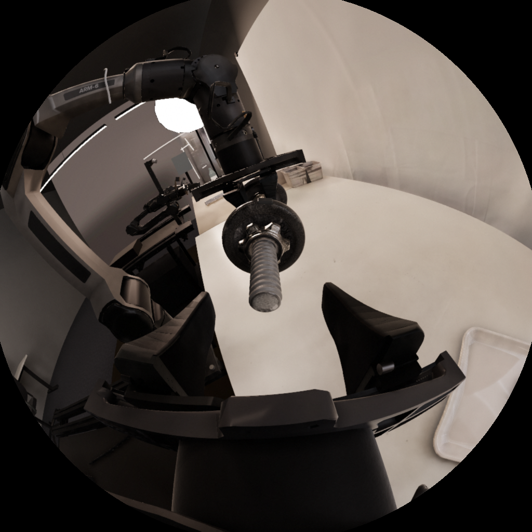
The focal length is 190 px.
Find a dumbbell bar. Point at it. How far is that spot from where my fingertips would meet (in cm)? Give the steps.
Where the fingertips would meet: pixel (267, 300), depth: about 12.3 cm
Dumbbell bar: pixel (265, 285), depth: about 13.1 cm
Ahead = object depth - fingertip depth = 13.1 - 12.3 = 0.8 cm
Right of the fingertips: about -0.1 cm
Down from the fingertips: about -0.9 cm
Total distance = sqrt(ahead^2 + right^2 + down^2) = sqrt(0.8^2 + (-0.1)^2 + (-0.9)^2) = 1.2 cm
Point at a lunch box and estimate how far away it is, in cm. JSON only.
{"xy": [303, 175], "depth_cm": 85.9}
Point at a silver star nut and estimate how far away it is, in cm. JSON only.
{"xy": [282, 246], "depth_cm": 19.3}
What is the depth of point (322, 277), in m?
0.378
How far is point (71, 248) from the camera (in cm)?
13.5
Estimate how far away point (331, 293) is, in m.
0.106
